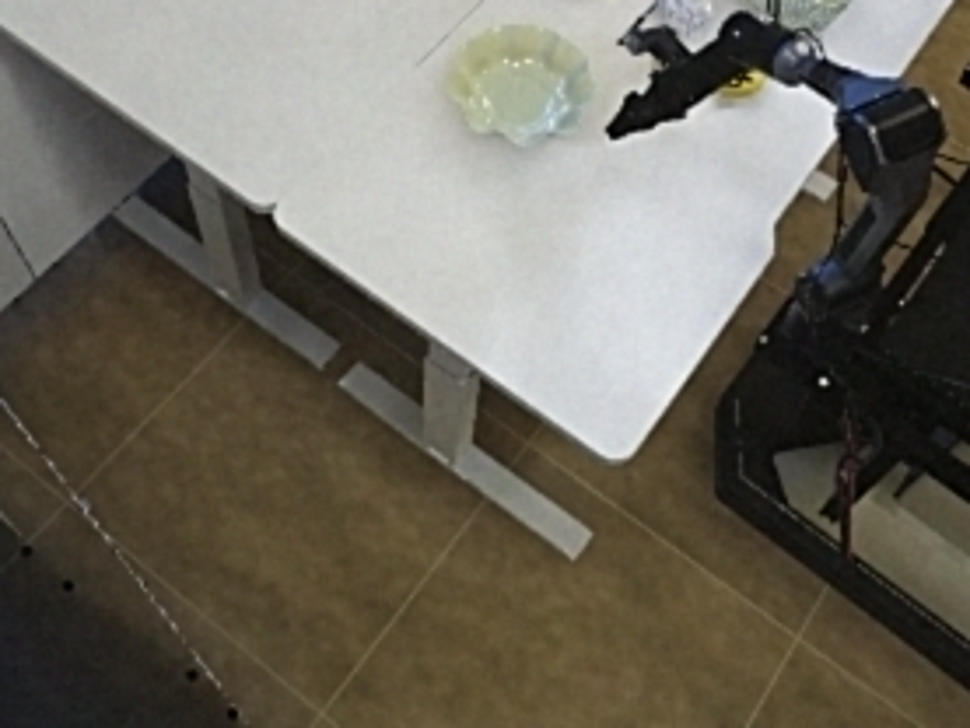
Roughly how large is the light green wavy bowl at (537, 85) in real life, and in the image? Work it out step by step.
Actual size ≈ 20.4 cm
Edges: (455, 61), (586, 104)
Size in pixels = sqrt((586 - 455)^2 + (104 - 61)^2) = 138 px
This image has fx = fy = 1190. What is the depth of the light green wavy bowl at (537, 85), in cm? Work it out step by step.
Distance = focal length * actual size / size in pixels = 1190 * 20.4 / 138 = 175.9 cm
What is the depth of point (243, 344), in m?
2.340
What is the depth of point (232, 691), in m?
2.012
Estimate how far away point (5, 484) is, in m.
2.157
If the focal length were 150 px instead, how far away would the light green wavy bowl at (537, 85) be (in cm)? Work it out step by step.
Distance = focal length * actual size / size in pixels = 150 * 20.4 / 138 = 22.2 cm
